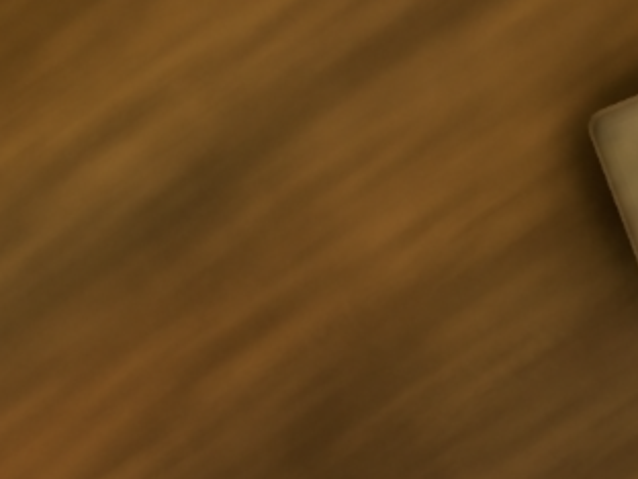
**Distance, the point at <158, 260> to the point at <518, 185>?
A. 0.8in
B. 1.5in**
B. 1.5in

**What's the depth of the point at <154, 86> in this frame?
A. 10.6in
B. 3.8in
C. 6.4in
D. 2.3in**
C. 6.4in

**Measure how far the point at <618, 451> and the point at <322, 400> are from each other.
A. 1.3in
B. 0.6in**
A. 1.3in

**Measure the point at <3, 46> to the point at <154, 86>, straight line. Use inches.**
0.6in

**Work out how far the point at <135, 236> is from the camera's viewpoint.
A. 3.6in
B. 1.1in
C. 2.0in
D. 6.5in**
D. 6.5in

